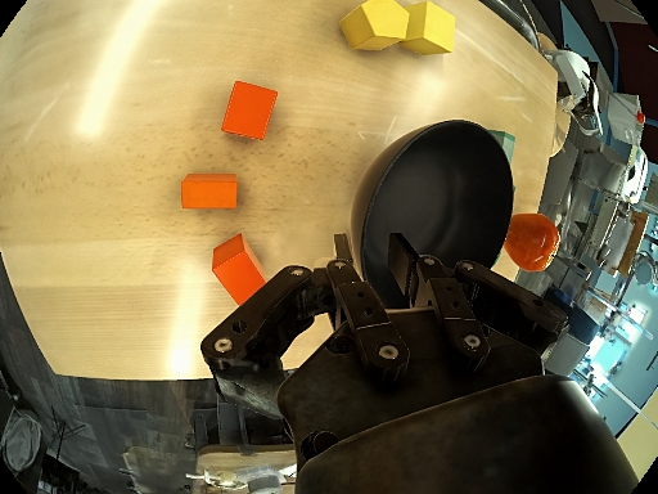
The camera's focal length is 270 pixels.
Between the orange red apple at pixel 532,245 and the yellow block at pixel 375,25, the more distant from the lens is the orange red apple.
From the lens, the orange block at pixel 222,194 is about 161 mm away.
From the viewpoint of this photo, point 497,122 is 253 mm away.
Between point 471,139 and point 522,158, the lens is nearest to point 471,139.
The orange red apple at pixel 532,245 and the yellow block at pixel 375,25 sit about 294 mm from each other.
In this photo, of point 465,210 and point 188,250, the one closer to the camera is point 188,250.
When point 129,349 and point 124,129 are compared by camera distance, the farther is point 129,349.
